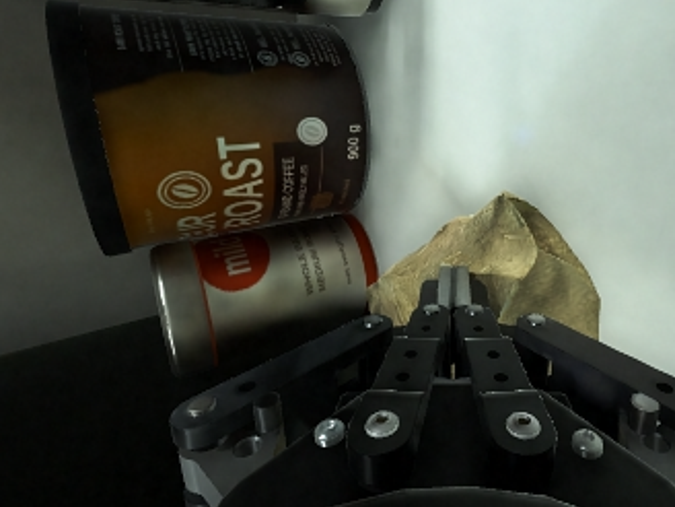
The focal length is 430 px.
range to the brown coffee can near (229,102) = 27.4 cm
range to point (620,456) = 7.5 cm
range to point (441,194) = 23.9 cm
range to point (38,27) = 38.9 cm
